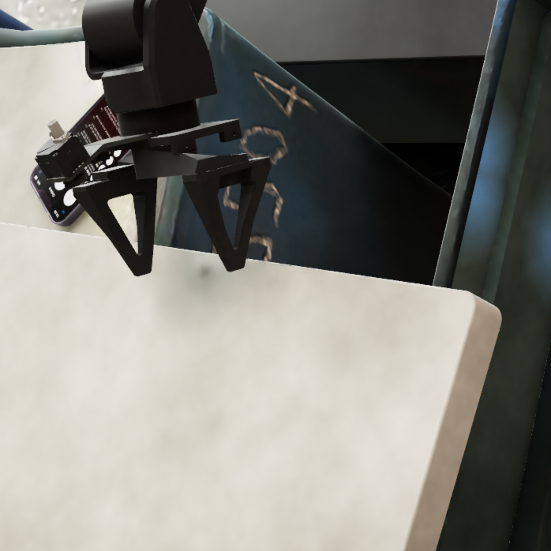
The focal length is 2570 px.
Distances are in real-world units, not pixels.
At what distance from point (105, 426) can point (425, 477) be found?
307mm

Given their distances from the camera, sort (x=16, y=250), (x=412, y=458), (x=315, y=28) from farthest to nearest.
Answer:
(x=315, y=28), (x=16, y=250), (x=412, y=458)

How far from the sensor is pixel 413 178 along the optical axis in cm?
240.7

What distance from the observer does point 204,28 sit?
7.090ft

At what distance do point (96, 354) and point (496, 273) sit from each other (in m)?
0.313

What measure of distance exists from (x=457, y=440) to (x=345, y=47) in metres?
0.648

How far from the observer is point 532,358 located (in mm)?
1972

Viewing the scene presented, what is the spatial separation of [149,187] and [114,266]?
0.145 m

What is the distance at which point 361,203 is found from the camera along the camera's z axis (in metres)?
2.318

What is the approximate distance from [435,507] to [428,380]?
0.289 feet

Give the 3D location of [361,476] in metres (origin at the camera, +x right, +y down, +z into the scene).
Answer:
(0.060, 0.139, 1.781)

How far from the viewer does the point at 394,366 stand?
5.886ft

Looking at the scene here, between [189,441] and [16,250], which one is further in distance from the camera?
[16,250]

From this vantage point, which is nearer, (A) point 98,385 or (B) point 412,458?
(B) point 412,458

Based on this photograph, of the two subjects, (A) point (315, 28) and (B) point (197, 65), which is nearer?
(B) point (197, 65)

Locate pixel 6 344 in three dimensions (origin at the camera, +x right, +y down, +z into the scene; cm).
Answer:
(-21.4, 5.5, 204.5)

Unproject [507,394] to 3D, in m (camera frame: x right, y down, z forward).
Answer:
(0.177, 0.090, 1.950)

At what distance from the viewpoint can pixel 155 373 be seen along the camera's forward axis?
1934 millimetres

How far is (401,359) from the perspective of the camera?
1.792m

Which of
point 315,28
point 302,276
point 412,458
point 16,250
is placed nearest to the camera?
point 412,458

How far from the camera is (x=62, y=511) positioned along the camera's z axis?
1948 millimetres

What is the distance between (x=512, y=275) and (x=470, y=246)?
0.147ft

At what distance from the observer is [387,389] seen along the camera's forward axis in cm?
179.1
